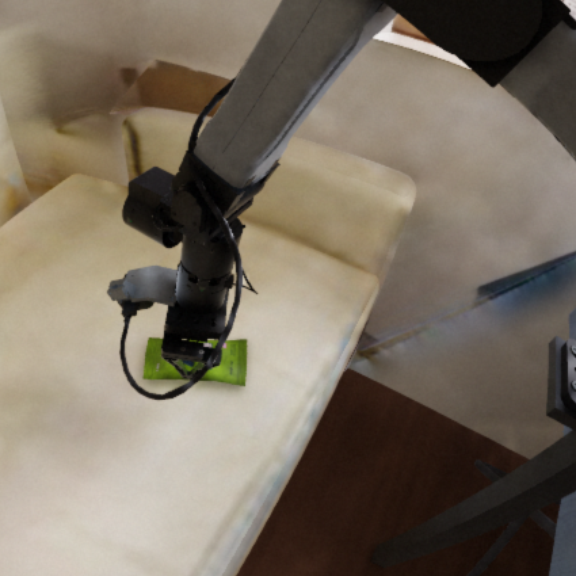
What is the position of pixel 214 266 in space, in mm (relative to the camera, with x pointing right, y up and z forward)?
(-71, 22, 389)

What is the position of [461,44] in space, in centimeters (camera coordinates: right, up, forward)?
(8.1, 11.9, 15.5)

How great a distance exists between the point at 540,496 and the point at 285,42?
1.577 feet

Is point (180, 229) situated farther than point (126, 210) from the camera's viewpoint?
No

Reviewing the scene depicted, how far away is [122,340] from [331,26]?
0.350m

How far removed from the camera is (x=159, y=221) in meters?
0.357

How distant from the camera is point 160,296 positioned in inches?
16.77

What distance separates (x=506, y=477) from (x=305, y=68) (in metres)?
0.482

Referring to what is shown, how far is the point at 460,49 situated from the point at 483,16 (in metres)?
0.021

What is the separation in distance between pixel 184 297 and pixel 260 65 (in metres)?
0.262

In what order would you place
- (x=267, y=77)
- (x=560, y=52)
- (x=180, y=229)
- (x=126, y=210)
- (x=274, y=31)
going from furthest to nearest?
(x=126, y=210) > (x=180, y=229) > (x=267, y=77) > (x=274, y=31) > (x=560, y=52)

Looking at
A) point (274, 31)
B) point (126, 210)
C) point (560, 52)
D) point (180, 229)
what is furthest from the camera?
point (126, 210)

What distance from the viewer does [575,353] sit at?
0.268 m

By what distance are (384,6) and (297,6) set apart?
0.049m

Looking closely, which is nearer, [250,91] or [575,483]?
[250,91]

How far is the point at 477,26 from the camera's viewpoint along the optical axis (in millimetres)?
145

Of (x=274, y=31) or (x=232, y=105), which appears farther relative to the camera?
(x=232, y=105)

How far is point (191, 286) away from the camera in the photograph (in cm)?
40.8

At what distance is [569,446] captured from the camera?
0.306 metres

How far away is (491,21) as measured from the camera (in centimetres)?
14.0

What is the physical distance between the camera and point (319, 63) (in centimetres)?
21.8

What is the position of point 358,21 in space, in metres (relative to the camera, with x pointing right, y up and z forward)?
(0.039, 0.150, 0.188)

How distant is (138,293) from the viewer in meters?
0.427
